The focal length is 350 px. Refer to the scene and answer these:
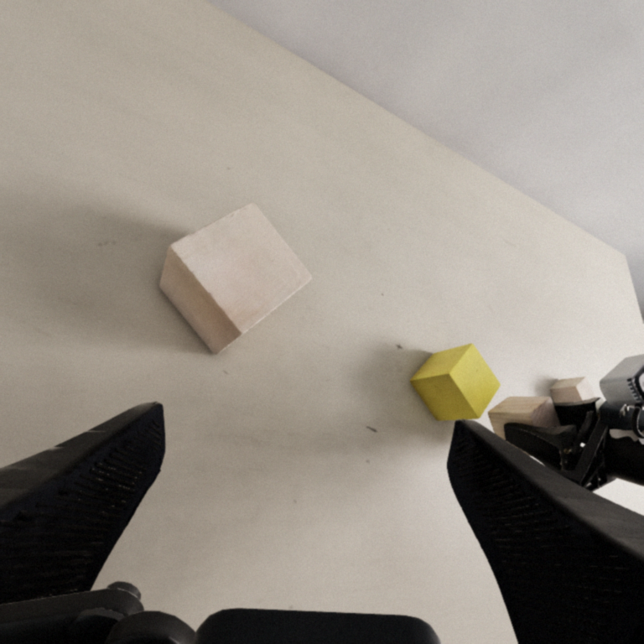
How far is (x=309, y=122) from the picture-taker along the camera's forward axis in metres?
0.45

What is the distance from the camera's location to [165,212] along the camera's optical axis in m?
0.33

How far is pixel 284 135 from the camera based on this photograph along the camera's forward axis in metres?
0.42

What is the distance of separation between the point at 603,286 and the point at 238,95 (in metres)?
0.81

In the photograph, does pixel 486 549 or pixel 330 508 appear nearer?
pixel 486 549

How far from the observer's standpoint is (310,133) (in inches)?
17.58

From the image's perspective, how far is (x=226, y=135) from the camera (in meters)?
0.38

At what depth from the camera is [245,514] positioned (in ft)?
0.94

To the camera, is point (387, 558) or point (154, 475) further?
point (387, 558)

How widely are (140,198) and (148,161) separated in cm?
4.2

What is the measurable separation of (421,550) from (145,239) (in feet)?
1.34

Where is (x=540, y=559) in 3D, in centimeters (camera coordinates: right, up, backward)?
(4.8, -5.2, -7.5)

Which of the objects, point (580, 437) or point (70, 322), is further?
point (580, 437)

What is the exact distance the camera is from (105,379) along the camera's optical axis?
10.48 inches

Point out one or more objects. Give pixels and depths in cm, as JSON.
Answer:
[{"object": "grey brown wooden cube", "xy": [512, 410], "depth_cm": 38.6}, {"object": "largest pale wooden cube", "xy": [245, 261], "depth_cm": 26.2}, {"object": "yellow cube", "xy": [454, 376], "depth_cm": 36.4}]

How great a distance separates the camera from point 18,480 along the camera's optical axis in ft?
0.22

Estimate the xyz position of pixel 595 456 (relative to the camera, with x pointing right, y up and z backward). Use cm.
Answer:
(23.9, -11.7, -30.2)

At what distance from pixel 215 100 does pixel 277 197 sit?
128mm
